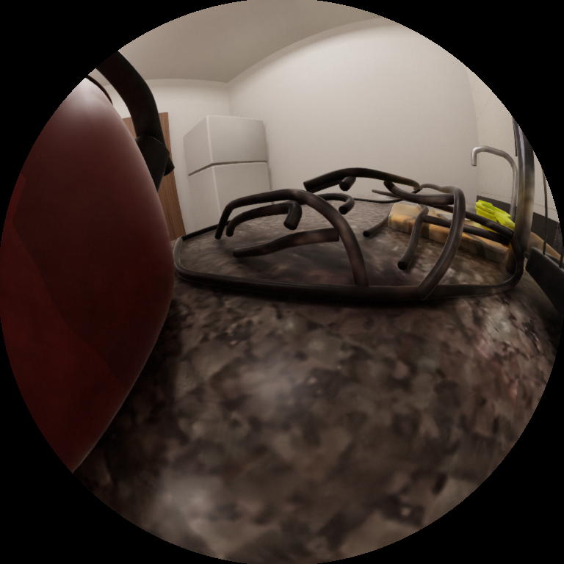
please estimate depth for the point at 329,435 3.3 cm
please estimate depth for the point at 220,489 2.2 cm
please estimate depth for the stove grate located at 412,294 6.7 cm
